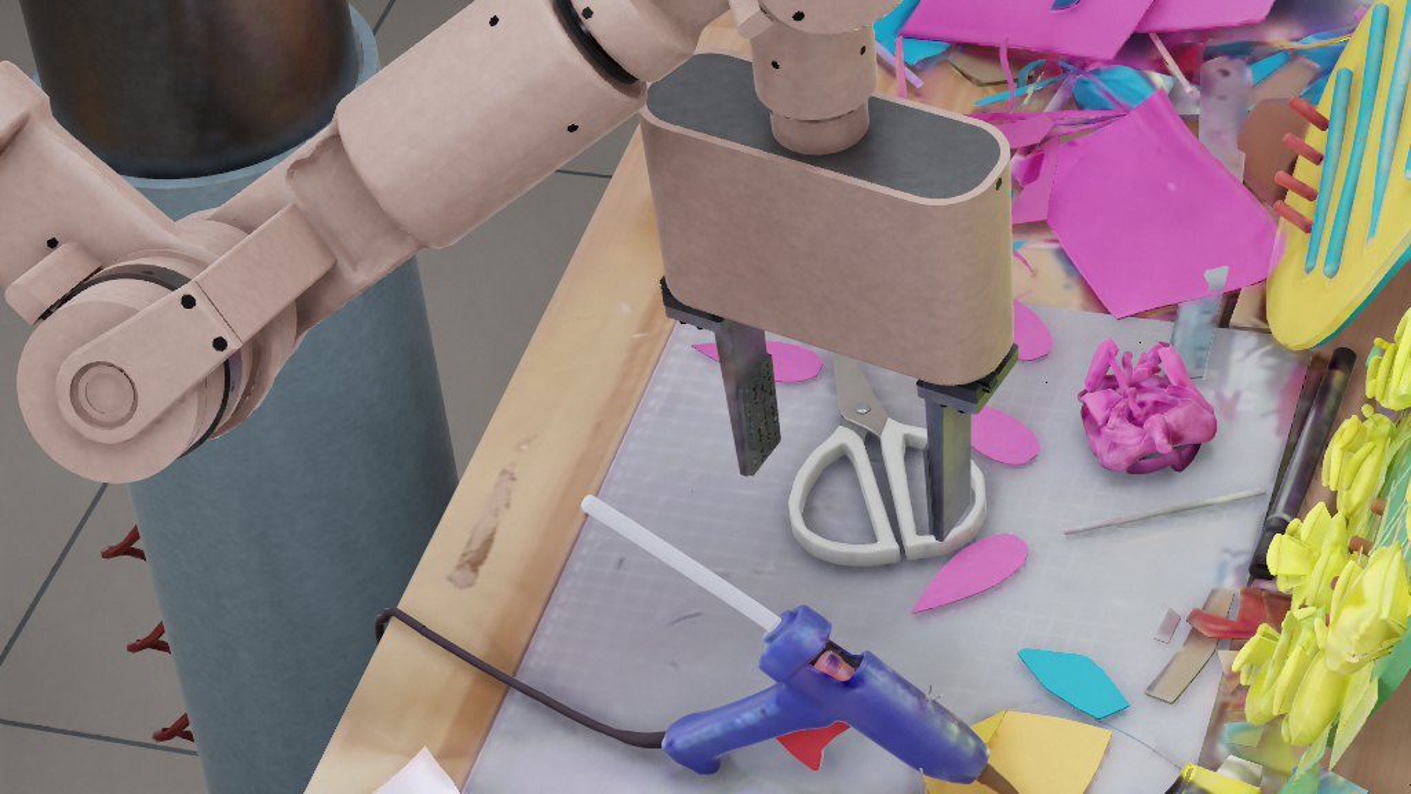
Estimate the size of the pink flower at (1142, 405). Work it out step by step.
True span: about 6.0 cm
Endpoints: (1082, 405), (1212, 405)
Span in pixels = 1212 - 1082 = 130 px
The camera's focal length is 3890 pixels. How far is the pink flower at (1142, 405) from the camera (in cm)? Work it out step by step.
Distance from the camera = focal length * true span / span in pixels = 3890 * 6.0 / 130 = 179.5 cm
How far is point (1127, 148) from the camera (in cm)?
189.9
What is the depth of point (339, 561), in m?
2.053
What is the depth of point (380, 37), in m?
3.324
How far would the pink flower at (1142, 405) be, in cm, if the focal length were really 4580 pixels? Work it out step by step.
Distance from the camera = focal length * true span / span in pixels = 4580 * 6.0 / 130 = 211.4 cm
